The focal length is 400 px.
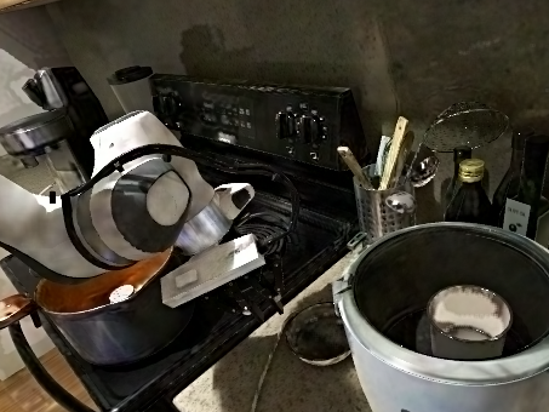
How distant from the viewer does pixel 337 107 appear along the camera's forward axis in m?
0.767

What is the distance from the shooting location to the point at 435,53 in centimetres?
68.5

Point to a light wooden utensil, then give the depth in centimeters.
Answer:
(387, 175), 77.3 centimeters

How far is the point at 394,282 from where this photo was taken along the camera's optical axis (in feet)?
1.897

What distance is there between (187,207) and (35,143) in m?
1.050

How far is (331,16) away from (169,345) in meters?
0.691

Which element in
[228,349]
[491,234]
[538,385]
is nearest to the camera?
[538,385]

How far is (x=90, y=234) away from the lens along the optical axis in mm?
417

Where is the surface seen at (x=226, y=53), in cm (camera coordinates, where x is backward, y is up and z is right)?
(-113.3, 39.4, -12.0)

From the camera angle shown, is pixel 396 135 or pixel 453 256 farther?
pixel 396 135

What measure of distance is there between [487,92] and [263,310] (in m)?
0.547

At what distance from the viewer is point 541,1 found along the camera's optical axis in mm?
540

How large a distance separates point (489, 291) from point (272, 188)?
2.239 feet

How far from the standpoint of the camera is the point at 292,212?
501 millimetres

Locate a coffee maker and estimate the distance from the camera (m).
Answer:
(68, 93), 1.375 m

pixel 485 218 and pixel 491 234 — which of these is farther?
pixel 485 218

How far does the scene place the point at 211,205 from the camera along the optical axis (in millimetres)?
526

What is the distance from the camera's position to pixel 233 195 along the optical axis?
1.830 ft

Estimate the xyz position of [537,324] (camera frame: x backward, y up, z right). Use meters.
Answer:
(-0.467, -0.151, 0.337)
